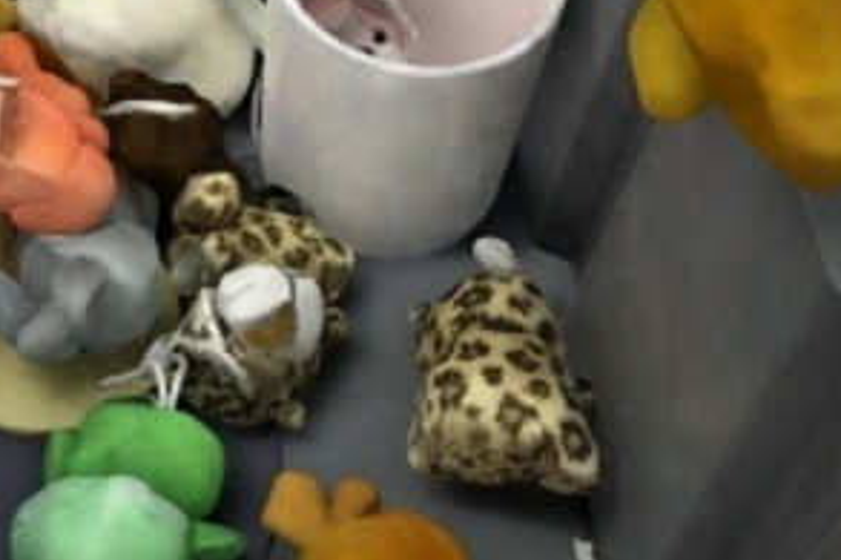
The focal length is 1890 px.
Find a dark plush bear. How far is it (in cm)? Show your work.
Position in the image: (156, 116)
Opposite edges: (117, 161), (220, 115)
Size in pixels = sqrt((220 - 117)**2 + (161 - 115)**2) = 113 px
True size ~ 3.1 cm
Distance = focal length * true size / size in pixels = 1890 * 3.1 / 113 = 51.8 cm
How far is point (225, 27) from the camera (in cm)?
55.4
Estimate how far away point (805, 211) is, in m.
0.365
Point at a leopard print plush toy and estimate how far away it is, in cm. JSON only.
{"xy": [265, 354], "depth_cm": 48.9}
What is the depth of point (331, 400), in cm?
51.2
